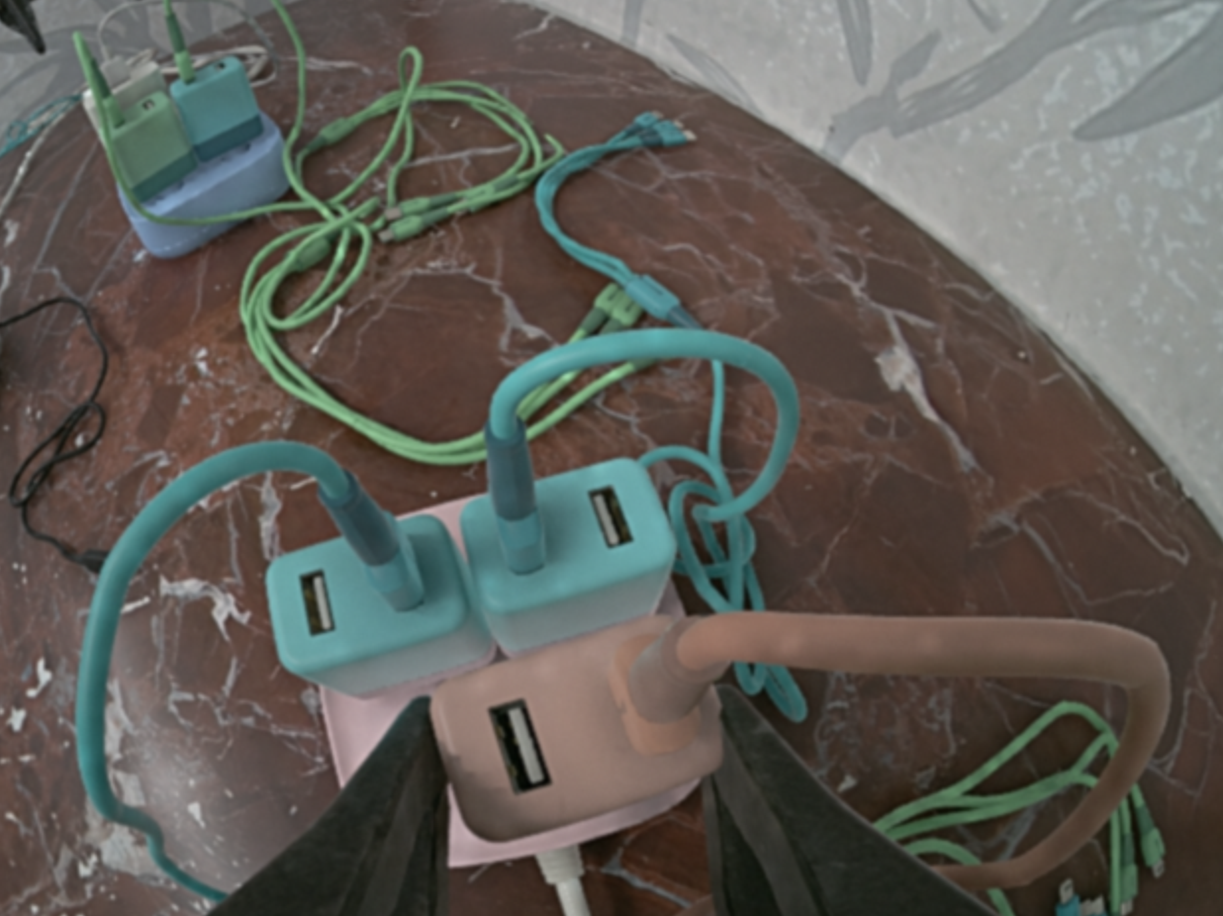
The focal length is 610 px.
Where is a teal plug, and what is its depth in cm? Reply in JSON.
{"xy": [517, 558], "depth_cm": 10.3}
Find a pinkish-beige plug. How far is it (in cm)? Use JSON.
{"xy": [652, 732], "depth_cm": 6.2}
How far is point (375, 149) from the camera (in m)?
0.32
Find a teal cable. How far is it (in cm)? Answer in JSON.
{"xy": [149, 535], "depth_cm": 5.3}
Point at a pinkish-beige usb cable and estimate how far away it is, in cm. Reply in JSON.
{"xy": [1032, 653], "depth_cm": 2.5}
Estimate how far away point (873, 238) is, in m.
0.28
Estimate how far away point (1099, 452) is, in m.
0.21
